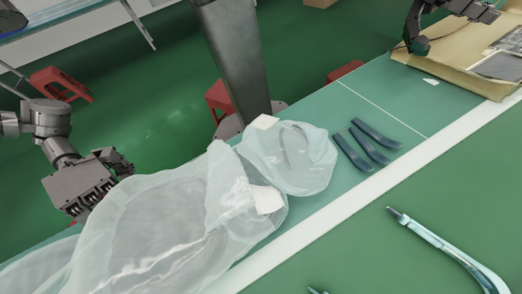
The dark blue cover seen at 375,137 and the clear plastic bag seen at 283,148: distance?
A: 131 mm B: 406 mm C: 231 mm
C
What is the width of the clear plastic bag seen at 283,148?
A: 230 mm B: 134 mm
A
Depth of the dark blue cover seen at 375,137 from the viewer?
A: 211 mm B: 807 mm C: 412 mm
C
